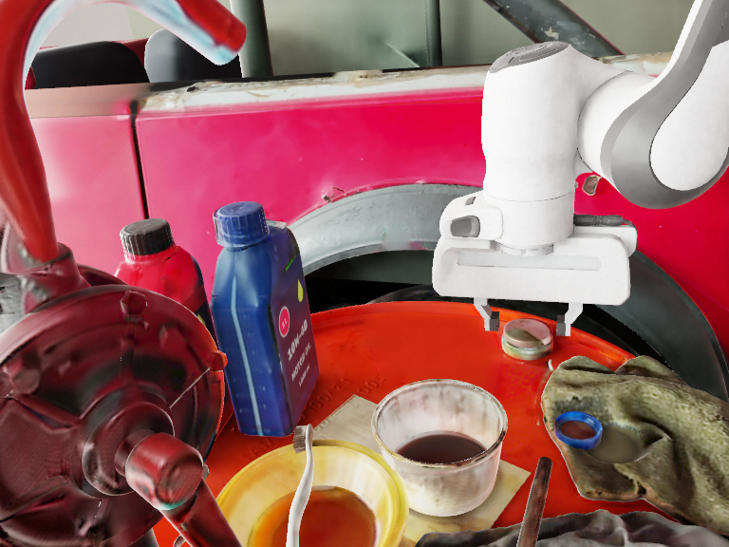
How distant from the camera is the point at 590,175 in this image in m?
0.791

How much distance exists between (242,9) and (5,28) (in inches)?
31.16

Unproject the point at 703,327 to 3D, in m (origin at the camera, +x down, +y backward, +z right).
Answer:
(0.071, -0.819, 0.451)

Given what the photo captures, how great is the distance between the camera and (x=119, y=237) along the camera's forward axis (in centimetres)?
111.0

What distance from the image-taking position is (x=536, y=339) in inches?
26.68

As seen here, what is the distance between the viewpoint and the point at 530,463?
0.544 metres

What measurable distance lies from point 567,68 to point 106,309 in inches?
17.27

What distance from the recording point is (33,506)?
0.260m

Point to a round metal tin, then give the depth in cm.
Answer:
(538, 352), 67.7 cm

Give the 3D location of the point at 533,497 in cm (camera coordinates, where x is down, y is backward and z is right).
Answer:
(16.9, -46.5, 12.8)

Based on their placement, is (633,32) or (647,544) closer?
(647,544)

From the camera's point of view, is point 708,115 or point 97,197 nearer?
point 708,115

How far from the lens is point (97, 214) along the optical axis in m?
1.103

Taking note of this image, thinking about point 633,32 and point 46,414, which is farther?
point 633,32

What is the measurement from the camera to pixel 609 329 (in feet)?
4.270

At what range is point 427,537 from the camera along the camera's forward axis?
0.458 meters

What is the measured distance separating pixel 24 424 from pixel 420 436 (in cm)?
38.4

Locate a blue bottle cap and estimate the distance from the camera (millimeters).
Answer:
[589, 437], 553 millimeters

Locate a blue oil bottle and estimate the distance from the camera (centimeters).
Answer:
(286, 375), 58.7 centimeters

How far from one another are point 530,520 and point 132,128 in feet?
2.800
